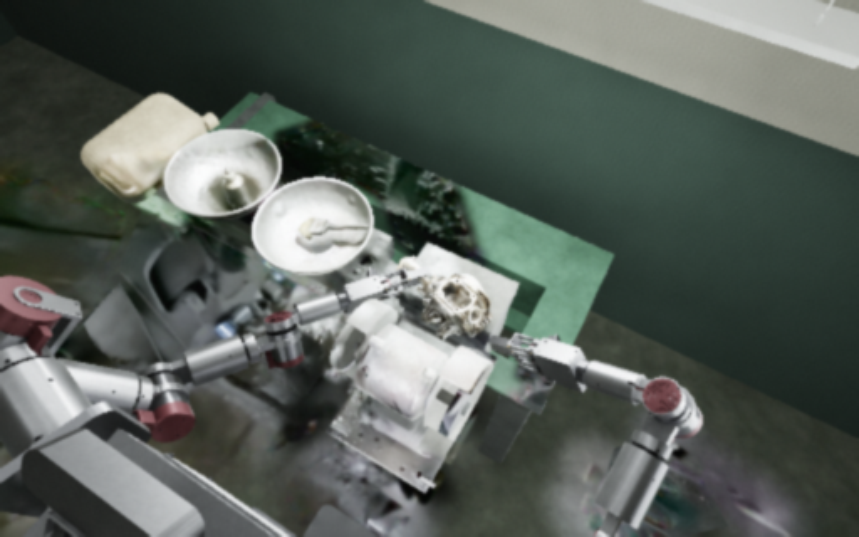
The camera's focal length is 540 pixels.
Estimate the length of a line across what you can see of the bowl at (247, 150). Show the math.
Real span ≈ 31.1 cm
Edges: (164, 174), (280, 174)
Span in pixels = 280 - 164 = 116 px
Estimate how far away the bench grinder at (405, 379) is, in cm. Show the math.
Real span ≈ 25.2 cm
Edges: (354, 352), (469, 414)
Span in pixels = √((469 - 354)² + (414 - 352)²) = 131 px
Depth = focal length · real span / span in pixels = 540 · 25.2 / 131 = 103.9 cm
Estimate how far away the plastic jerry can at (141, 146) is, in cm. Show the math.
Real span ≈ 32.6 cm
Edges: (104, 184), (184, 104)
Span in pixels = √((184 - 104)² + (184 - 104)²) = 113 px
Depth = focal length · real span / span in pixels = 540 · 32.6 / 113 = 155.8 cm
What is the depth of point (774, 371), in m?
2.152
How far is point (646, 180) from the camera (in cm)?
176.1
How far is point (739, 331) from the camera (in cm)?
208.0
